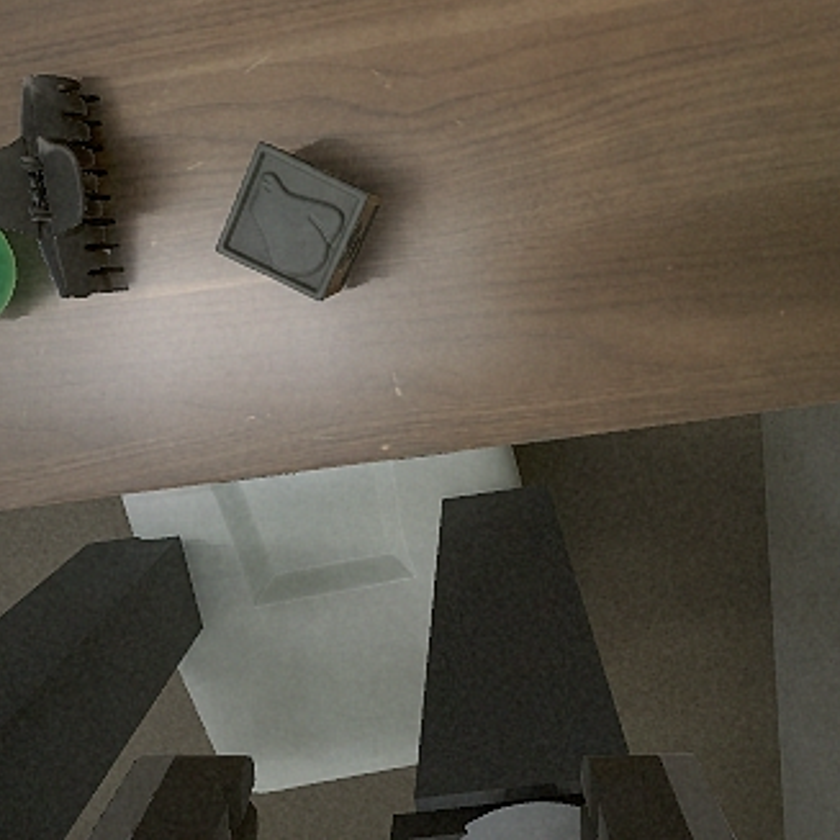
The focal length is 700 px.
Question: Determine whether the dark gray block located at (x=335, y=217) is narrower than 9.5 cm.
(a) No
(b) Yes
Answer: b

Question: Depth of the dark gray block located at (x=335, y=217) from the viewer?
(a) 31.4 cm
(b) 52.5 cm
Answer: a

